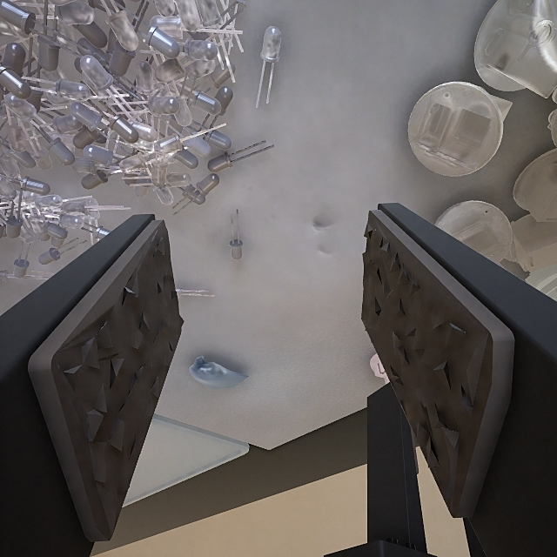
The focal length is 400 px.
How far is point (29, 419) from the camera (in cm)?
3.4
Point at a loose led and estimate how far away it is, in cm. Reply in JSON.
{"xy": [271, 40], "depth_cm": 11.4}
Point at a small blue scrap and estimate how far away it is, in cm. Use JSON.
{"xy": [215, 376], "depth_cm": 24.3}
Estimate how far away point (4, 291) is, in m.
0.20
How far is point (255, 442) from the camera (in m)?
0.35
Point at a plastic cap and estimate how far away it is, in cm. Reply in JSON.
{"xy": [466, 118], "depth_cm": 13.7}
